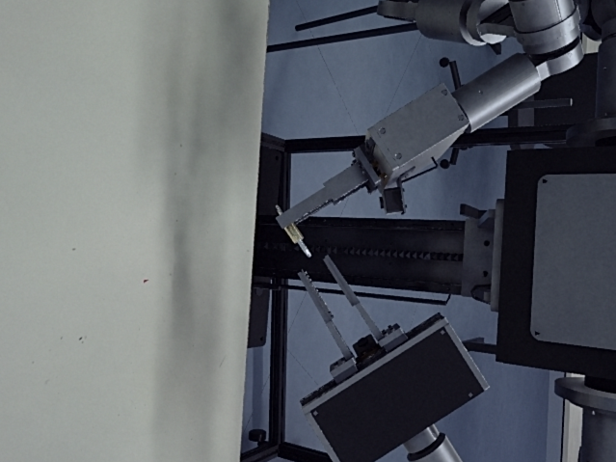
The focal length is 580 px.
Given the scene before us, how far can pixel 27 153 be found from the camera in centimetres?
48.4

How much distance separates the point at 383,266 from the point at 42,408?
0.78 m

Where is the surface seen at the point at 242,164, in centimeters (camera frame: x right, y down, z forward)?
(-8.0, -8.2, 71.2)

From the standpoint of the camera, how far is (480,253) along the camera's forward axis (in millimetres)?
1008

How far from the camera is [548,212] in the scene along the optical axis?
0.74m

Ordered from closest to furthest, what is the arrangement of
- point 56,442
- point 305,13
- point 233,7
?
point 56,442, point 233,7, point 305,13

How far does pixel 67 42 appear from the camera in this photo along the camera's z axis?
51.0 cm

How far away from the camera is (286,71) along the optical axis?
6.769ft

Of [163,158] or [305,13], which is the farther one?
[305,13]

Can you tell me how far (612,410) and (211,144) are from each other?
577mm

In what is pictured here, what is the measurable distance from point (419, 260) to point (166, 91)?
0.68 meters

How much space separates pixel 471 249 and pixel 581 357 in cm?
33.8

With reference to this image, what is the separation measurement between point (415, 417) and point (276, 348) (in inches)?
54.50

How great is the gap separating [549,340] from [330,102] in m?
1.74

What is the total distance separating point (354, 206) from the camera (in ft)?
8.27

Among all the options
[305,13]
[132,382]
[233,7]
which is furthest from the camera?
[305,13]

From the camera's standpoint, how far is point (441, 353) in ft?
1.77

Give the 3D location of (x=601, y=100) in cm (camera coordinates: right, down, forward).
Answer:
(40.2, -17.9, 77.5)

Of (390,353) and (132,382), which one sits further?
(132,382)

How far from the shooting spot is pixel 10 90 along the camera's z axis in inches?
18.48

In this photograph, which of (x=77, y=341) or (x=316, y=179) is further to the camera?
(x=316, y=179)

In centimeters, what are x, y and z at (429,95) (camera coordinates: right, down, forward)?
(10.3, -11.6, 48.7)

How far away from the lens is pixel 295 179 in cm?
213.4
